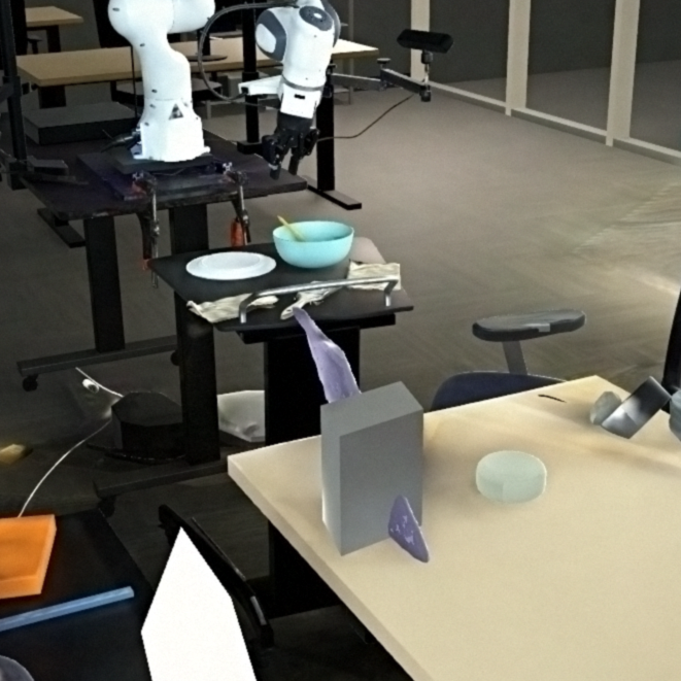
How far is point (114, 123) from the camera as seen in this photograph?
3433 millimetres

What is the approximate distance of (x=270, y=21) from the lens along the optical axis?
8.032ft

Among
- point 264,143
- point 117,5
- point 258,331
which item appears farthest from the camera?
point 117,5

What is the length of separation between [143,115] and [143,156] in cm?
9.4

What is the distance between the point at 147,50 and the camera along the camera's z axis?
9.217 feet

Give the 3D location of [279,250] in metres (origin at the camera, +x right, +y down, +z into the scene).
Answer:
(-0.129, -0.189, 2.628)

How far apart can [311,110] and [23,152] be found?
984 mm

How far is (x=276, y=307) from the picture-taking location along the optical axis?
240.6 centimetres

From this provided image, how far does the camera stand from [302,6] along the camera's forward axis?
2419mm

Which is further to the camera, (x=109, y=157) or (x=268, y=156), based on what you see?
(x=109, y=157)

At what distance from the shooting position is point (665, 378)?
96.95 inches

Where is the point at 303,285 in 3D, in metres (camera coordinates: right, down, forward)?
(-0.067, -0.099, 2.246)

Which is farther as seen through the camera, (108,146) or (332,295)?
(108,146)

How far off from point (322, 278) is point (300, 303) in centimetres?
18.9

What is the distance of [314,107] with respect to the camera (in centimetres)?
244.5

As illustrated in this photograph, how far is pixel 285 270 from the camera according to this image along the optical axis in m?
2.63

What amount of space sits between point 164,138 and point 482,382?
95.7 centimetres
